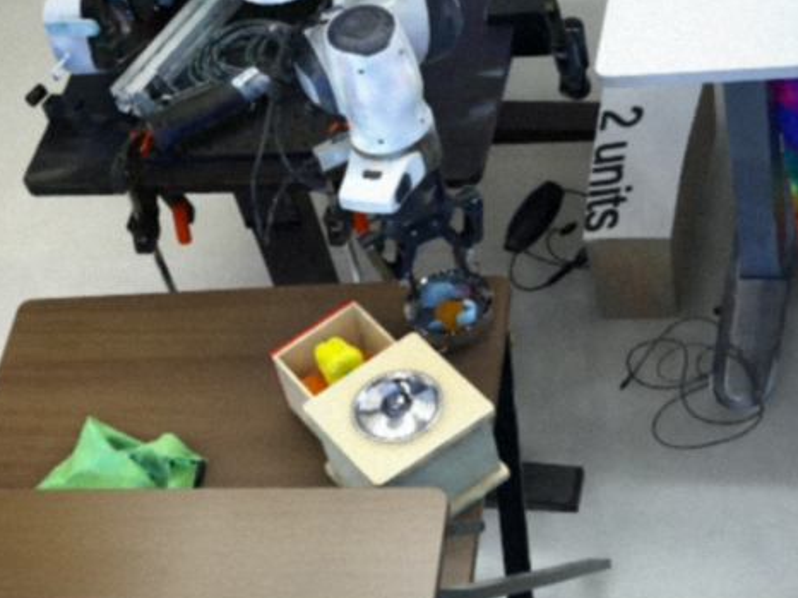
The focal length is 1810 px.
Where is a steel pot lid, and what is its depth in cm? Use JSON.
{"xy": [396, 394], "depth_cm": 187.3}
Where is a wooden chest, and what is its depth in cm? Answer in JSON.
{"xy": [475, 466], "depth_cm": 189.6}
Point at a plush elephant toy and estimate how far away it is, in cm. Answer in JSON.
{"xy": [447, 314], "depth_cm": 203.9}
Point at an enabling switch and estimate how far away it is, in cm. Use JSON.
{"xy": [233, 89], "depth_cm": 223.5}
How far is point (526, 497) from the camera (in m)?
2.716
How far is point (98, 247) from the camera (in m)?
3.399
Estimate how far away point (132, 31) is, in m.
2.369
